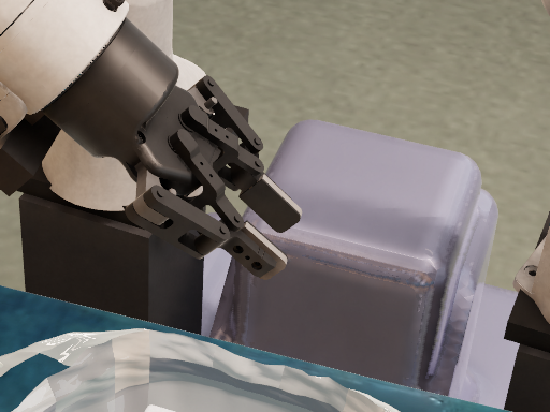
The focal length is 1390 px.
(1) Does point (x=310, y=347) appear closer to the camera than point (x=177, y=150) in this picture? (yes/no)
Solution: no
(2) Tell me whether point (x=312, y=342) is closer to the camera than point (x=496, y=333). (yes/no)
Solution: yes
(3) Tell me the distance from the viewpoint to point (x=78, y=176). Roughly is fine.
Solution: 4 ft or so.
